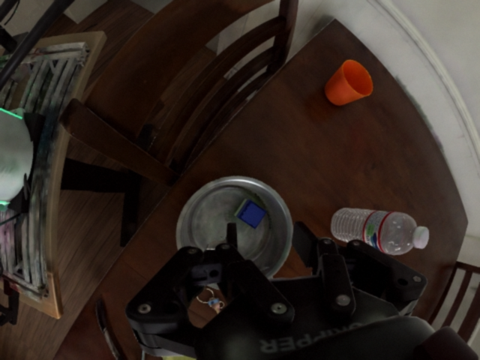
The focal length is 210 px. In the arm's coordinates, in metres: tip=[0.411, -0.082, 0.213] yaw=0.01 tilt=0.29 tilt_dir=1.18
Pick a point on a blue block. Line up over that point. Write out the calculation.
Blue block: at (245, 214)
Spot straight below the gripper: (232, 212)
Error right in the image ~ 0.012 m
Error up in the image ~ 0.000 m
Image right, in the arm's axes = (cos(yaw), sin(yaw)) = (cos(0.01), sin(0.01)) = (1.000, 0.010)
Image up, in the arm's axes = (-sin(yaw), cos(yaw)) = (-0.010, 1.000)
Move = error right * image right + error up * image up = 0.012 * (1.000, 0.010) + 0.000 * (-0.010, 1.000) = (0.012, 0.000) m
New position = tip + move = (0.411, -0.082) + (0.012, 0.000) = (0.423, -0.082) m
Distance to move = sqrt(0.012**2 + 0.000**2) = 0.012 m
Lined up before moving (within 0.02 m)? 0.012 < 0.02, so yes
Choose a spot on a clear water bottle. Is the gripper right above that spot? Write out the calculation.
Clear water bottle: at (364, 223)
Spot straight below the gripper: (232, 212)
Error right in the image ~ 0.189 m
Error up in the image ~ -0.016 m
Image right, in the arm's axes = (cos(yaw), sin(yaw)) = (cos(0.01), sin(0.01)) = (1.000, 0.010)
Image up, in the arm's axes = (-sin(yaw), cos(yaw)) = (-0.010, 1.000)
Move = error right * image right + error up * image up = 0.189 * (1.000, 0.010) + (-0.016) * (-0.010, 1.000) = (0.189, -0.014) m
New position = tip + move = (0.411, -0.082) + (0.189, -0.014) = (0.600, -0.096) m
Distance to move = sqrt(0.189**2 + (-0.014)**2) = 0.190 m
Lined up (within 0.02 m)? 0.190 >= 0.02, so no
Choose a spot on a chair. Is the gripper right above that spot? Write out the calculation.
Chair: at (150, 62)
Spot straight below the gripper: (232, 212)
Error right in the image ~ -0.113 m
Error up in the image ~ 0.164 m
Image right, in the arm's axes = (cos(yaw), sin(yaw)) = (cos(0.01), sin(0.01)) = (1.000, 0.010)
Image up, in the arm's axes = (-sin(yaw), cos(yaw)) = (-0.010, 1.000)
Move = error right * image right + error up * image up = -0.113 * (1.000, 0.010) + 0.164 * (-0.010, 1.000) = (-0.115, 0.163) m
New position = tip + move = (0.411, -0.082) + (-0.115, 0.163) = (0.296, 0.081) m
Distance to move = sqrt((-0.115)**2 + 0.163**2) = 0.199 m
Lined up (within 0.02 m)? 0.199 >= 0.02, so no
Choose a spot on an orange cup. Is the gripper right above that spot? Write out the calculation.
Orange cup: at (343, 86)
Spot straight below the gripper: (232, 212)
Error right in the image ~ 0.186 m
Error up in the image ~ 0.221 m
Image right, in the arm's axes = (cos(yaw), sin(yaw)) = (cos(0.01), sin(0.01)) = (1.000, 0.010)
Image up, in the arm's axes = (-sin(yaw), cos(yaw)) = (-0.010, 1.000)
Move = error right * image right + error up * image up = 0.186 * (1.000, 0.010) + 0.221 * (-0.010, 1.000) = (0.184, 0.223) m
New position = tip + move = (0.411, -0.082) + (0.184, 0.223) = (0.595, 0.141) m
Distance to move = sqrt(0.184**2 + 0.223**2) = 0.289 m
Lined up (within 0.02 m)? 0.289 >= 0.02, so no
